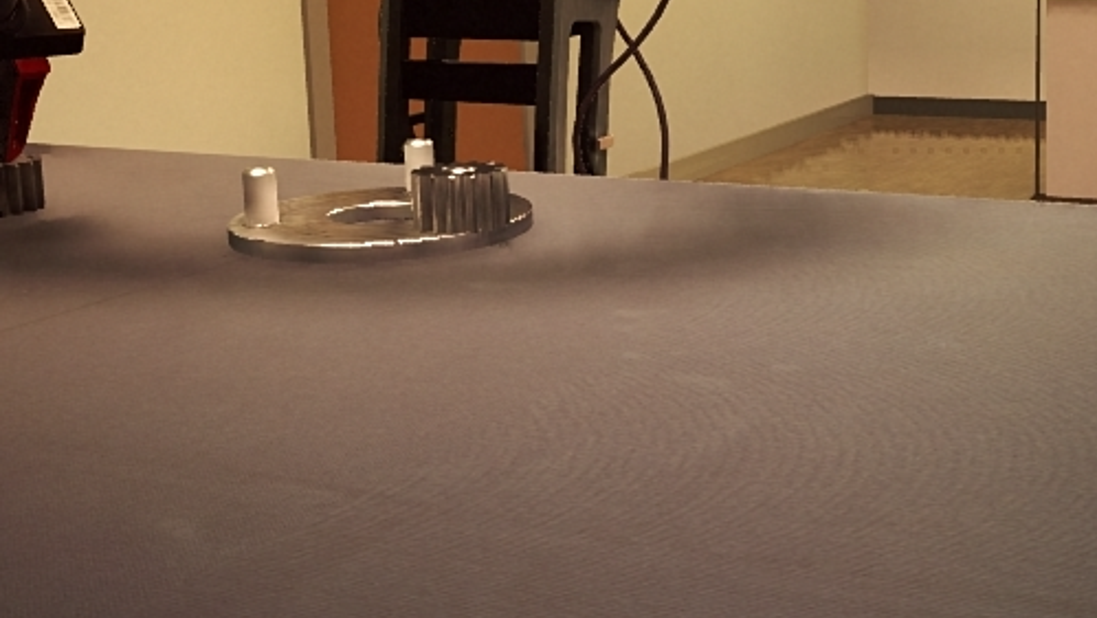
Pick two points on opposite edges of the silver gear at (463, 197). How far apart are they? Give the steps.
Physical size ~ 4.3 cm
Edges: (411, 201), (509, 195)
Size in the image = sqrt((509 - 411)**2 + (201 - 195)**2) = 98 px
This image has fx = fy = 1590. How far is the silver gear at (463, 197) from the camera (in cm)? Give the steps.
Depth = focal length * physical size / size in the image = 1590 * 4.3 / 98 = 69.8 cm
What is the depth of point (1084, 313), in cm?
55.4
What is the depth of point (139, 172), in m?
0.919
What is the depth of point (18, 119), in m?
0.768
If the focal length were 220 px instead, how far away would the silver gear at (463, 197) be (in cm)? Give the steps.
Depth = focal length * physical size / size in the image = 220 * 4.3 / 98 = 9.7 cm
